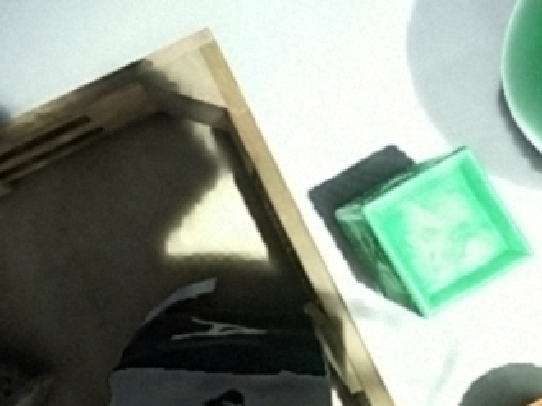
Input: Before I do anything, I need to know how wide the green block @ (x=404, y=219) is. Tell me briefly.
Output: Looks like 7.3cm.
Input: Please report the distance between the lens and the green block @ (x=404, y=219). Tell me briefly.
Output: Looks like 18.7cm.
